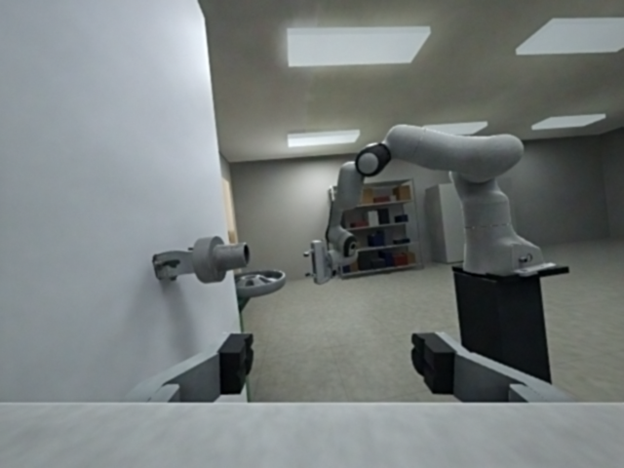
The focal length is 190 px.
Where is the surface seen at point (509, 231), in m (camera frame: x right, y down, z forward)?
(0.569, -0.007, 0.555)

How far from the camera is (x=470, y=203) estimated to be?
0.59 meters

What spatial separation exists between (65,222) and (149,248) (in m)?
0.10

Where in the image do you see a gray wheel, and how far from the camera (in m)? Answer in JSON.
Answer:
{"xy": [255, 282], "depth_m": 0.757}

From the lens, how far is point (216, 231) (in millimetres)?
496

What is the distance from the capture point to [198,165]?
0.43m

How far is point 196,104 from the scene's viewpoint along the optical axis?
0.46 meters

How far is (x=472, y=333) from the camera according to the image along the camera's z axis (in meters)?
0.62

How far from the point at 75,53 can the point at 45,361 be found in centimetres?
27.9

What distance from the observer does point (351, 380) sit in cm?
132.7

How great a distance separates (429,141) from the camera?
59.8 cm

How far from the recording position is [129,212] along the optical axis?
0.23m

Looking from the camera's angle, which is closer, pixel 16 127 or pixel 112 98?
pixel 16 127

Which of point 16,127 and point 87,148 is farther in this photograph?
point 87,148

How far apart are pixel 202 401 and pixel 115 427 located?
0.129 ft

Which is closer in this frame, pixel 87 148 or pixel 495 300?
pixel 87 148

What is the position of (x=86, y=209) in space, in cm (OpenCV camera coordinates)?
(-21.6, -2.4, 18.5)

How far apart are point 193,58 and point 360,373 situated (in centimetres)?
180.9
